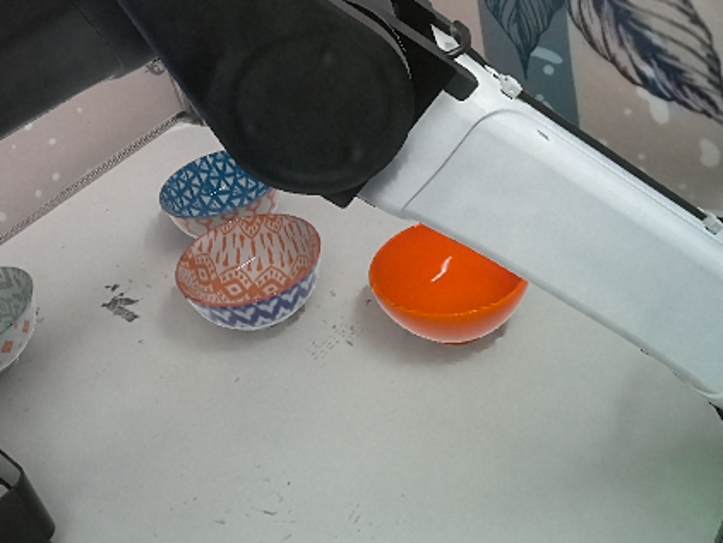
Quick one: is the orange patterned bowl at pixel (281, 257) under 5 centimetres wide? Yes or no?
Answer:
No
